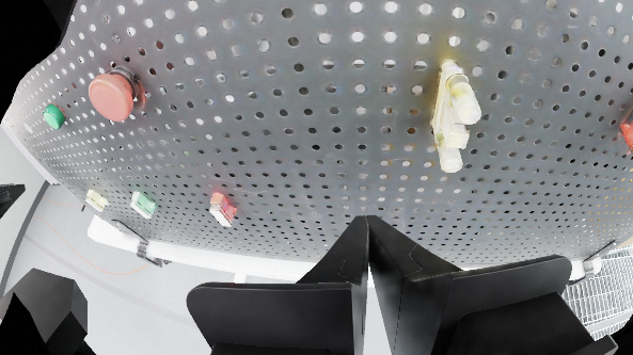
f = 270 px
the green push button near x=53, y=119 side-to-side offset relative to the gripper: Left: 28.0 cm.
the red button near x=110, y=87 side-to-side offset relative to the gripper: Left: 15.1 cm.
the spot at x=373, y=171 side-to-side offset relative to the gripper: Right: 1.5 cm.
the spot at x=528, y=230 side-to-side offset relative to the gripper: Right: 21.0 cm.
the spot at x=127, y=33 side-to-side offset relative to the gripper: Left: 13.6 cm.
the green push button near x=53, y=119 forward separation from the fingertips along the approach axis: 6.0 cm.
